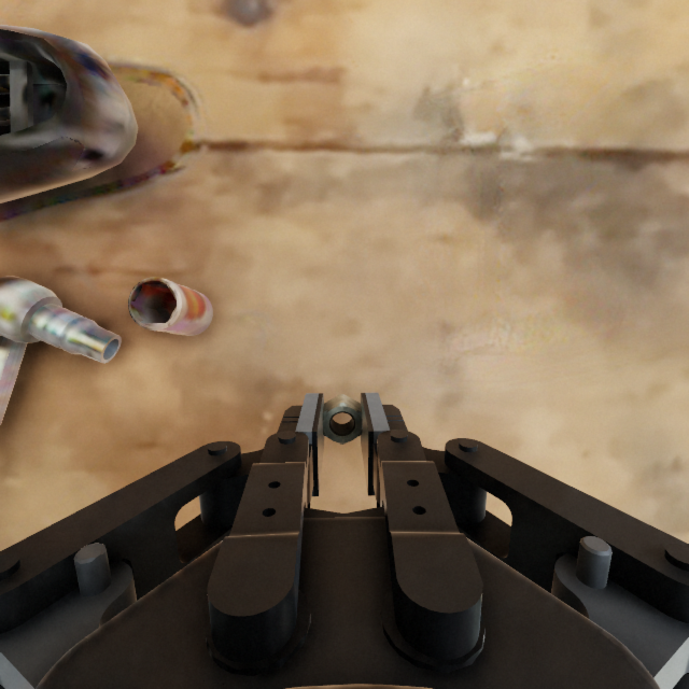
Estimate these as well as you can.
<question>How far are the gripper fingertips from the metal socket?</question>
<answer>about 8 cm</answer>
